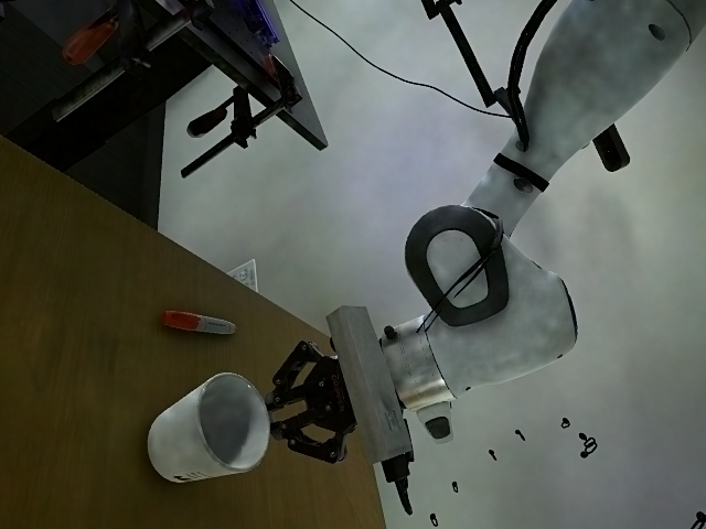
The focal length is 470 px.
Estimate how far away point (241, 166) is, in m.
1.58
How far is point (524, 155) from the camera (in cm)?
51.1
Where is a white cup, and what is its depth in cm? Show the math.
Location: (180, 447)
Edge pixels: (183, 397), (236, 472)
Size in the image = √((236 − 183)² + (472 − 397)²) = 92 px
Physical size ≈ 8.7 cm
Depth = focal length × physical size / size in the image = 470 × 8.7 / 92 = 44.4 cm
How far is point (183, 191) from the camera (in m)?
1.70
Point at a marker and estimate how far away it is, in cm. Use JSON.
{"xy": [207, 324], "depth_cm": 62.5}
